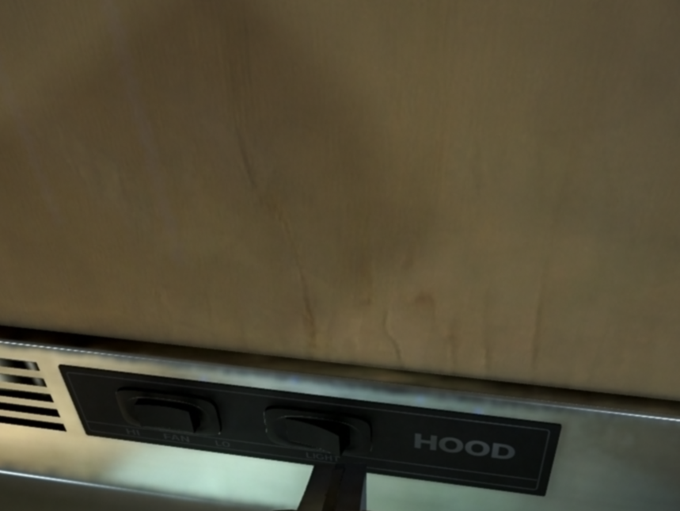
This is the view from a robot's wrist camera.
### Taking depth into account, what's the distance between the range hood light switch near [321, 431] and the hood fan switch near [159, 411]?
approximately 4.9 centimetres

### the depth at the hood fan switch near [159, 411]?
approximately 18.8 centimetres

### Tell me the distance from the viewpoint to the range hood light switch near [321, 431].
approximately 17.7 centimetres

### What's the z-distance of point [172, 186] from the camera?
approximately 15.3 centimetres

